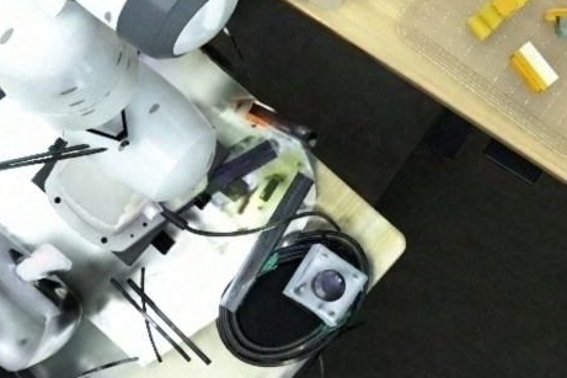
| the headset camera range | 4 feet |
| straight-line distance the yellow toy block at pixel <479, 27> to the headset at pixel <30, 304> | 2 feet |
